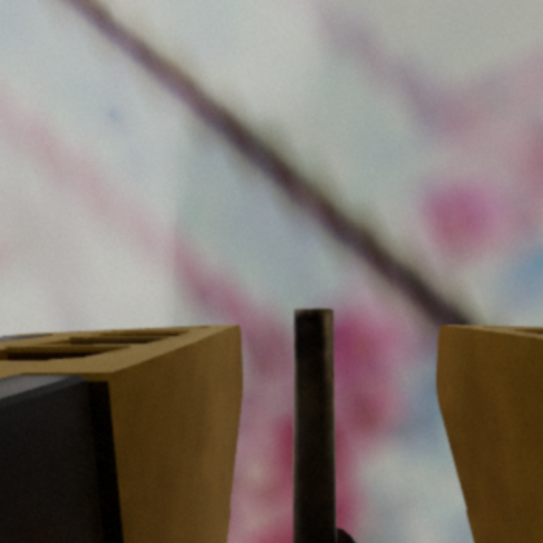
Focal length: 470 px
From where this photo was taken, how far away is the surface at x=218, y=395? Tell me briefly.
Answer:
Maybe 2.5 in.
What distance is the surface at x=529, y=353 from the camera at? Tell me briefly.
Answer:
Estimated at 1.9 in.
If you stretched a string from the surface at x=529, y=353 straight to the surface at x=218, y=395, how long would it be? Tell me briefly.
Answer:
Best guess: 1.5 in.
Quick one: the surface at x=203, y=458 or the surface at x=455, y=338, which is farther out from the camera? Tell me briefly.
Answer:
The surface at x=455, y=338, I'd say.
distance camera the surface at x=211, y=381
Tell me briefly.
Answer:
Depth: 2.2 in.
